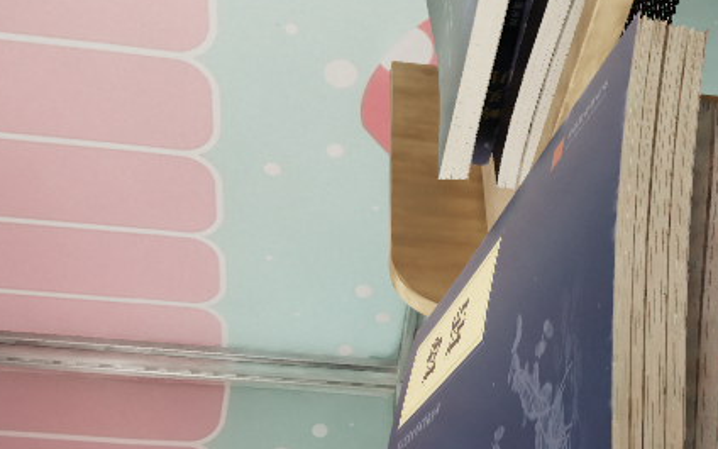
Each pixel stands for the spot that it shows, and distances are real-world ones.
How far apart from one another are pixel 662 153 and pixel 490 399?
74mm

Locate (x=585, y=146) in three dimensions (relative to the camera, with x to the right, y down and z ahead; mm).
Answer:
(48, -16, 193)

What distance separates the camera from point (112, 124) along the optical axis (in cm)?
84.6

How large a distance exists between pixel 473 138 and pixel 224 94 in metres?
0.465

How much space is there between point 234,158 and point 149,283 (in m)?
0.205

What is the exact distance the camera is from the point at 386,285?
0.971m

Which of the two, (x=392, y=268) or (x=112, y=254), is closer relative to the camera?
(x=392, y=268)

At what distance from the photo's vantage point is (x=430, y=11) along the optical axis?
0.488 metres

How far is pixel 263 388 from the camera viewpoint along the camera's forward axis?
103.9 cm

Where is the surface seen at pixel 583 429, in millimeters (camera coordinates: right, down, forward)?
(39, 36, 154)

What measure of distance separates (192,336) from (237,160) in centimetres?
26.7

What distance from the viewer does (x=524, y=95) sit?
377 millimetres

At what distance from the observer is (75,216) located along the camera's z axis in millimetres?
923

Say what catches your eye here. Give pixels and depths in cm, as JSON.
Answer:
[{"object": "blue book", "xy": [495, 380], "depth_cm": 21.1}]

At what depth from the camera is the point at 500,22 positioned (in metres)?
0.349

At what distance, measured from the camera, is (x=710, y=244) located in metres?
0.171
